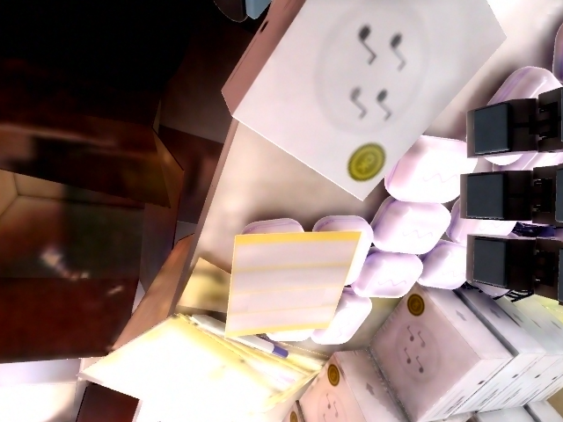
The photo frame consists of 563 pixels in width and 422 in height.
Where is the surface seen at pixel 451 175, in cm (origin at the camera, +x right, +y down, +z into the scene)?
(12.0, -2.5, 21.0)

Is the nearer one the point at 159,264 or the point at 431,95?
the point at 431,95

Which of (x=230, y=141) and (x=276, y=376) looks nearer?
(x=230, y=141)

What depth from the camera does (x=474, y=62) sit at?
142mm

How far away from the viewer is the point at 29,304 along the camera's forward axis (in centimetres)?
67.1

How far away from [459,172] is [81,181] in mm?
463

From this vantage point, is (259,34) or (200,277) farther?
(200,277)

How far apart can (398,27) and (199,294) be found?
8.44 inches

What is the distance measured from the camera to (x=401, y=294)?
27.5 cm

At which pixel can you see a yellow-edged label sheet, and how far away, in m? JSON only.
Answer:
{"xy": [188, 353], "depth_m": 0.267}

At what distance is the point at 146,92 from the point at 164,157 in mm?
312

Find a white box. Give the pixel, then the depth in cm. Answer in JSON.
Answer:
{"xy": [350, 61], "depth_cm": 12.7}

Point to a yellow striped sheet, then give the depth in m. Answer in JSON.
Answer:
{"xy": [286, 272], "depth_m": 0.218}

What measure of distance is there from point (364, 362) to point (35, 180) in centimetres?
98.9

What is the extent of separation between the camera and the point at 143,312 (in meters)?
0.61

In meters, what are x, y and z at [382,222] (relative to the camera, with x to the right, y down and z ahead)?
(0.077, 0.009, 0.229)

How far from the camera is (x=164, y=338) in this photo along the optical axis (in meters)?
0.25

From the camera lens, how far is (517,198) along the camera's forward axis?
14.2cm

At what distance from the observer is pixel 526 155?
0.728 ft

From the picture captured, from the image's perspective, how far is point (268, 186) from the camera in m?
0.21
